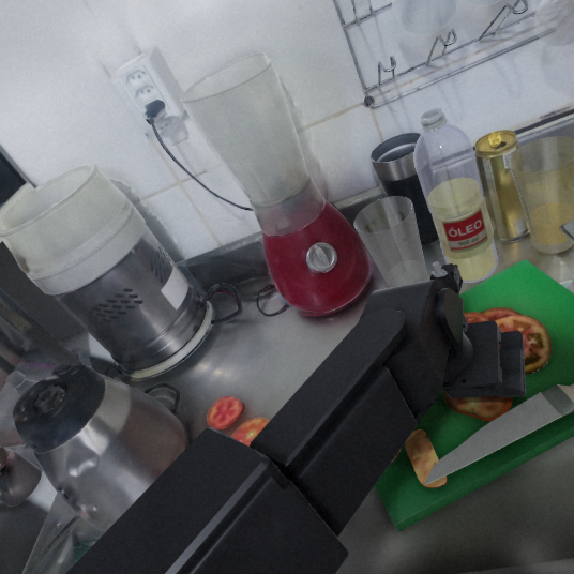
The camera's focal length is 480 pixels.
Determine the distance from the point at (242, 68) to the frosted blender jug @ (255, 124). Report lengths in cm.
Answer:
14.8
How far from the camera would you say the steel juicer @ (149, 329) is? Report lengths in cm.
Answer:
82.3
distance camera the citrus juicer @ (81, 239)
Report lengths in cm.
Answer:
72.1
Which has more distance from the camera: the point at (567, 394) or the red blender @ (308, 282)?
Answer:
red blender @ (308, 282)
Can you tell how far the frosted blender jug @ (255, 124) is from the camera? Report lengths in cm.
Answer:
63.5
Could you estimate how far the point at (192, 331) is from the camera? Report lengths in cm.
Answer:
87.1
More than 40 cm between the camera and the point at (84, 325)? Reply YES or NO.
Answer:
YES.
